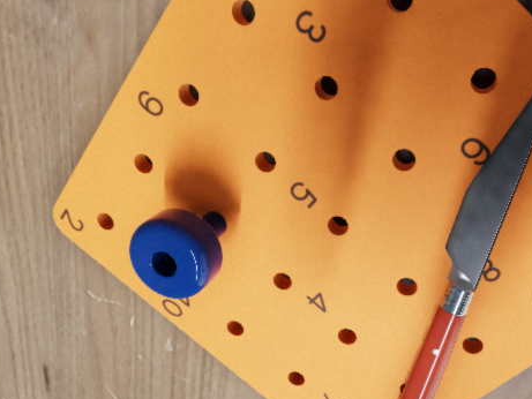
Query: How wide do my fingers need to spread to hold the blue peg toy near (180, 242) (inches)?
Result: About 1.4in, judging by the image.
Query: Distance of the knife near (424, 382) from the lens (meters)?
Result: 0.231m.
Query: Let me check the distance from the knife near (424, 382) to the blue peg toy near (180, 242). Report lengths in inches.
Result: The distance is about 4.7in.
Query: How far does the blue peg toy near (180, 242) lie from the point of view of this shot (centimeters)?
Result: Around 19.0cm.
